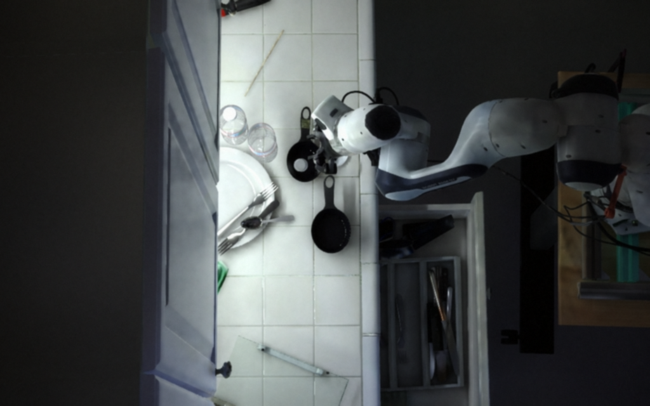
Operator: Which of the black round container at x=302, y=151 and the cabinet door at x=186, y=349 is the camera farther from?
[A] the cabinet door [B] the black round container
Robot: [B]
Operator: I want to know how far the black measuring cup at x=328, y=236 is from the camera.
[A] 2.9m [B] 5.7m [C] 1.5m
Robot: [A]
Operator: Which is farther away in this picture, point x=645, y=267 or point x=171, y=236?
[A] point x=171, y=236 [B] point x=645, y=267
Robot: [B]
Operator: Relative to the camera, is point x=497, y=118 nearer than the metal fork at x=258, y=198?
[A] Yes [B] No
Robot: [A]
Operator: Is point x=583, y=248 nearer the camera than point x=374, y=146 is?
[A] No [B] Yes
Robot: [A]
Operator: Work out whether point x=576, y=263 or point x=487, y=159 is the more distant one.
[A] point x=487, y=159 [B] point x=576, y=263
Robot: [B]
